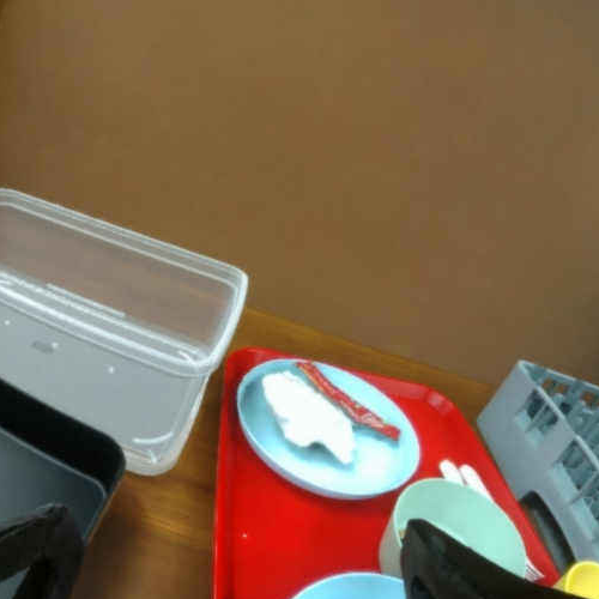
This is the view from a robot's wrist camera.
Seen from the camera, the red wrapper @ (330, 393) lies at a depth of 37.9cm.
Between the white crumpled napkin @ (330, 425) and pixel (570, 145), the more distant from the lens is pixel (570, 145).
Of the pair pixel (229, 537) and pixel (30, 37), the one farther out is pixel (30, 37).
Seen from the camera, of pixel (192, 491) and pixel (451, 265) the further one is pixel (451, 265).
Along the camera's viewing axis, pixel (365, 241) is 54.1cm out.
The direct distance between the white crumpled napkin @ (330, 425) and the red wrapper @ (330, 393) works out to 4.7cm.
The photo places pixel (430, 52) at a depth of 44.1cm.
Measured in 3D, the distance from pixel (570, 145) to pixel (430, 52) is 26.7cm.
